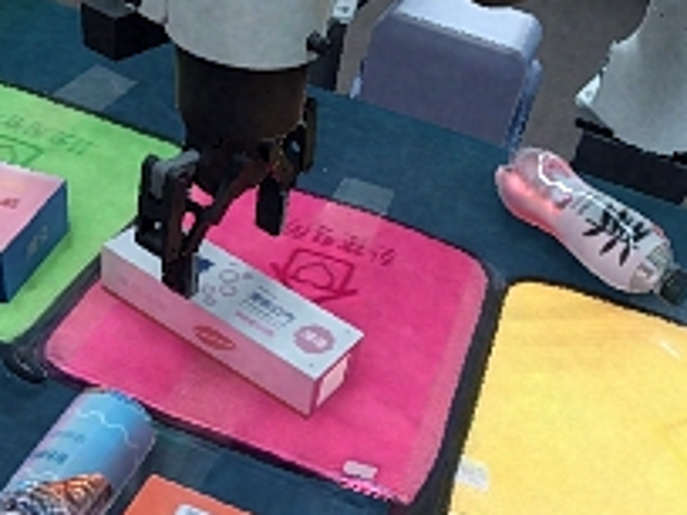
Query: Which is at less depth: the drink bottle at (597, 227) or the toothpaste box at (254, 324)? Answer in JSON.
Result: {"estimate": "toothpaste box"}
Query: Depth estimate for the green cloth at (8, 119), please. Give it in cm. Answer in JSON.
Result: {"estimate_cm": 77.7}
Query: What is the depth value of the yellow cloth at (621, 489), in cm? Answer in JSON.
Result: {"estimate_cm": 54.9}
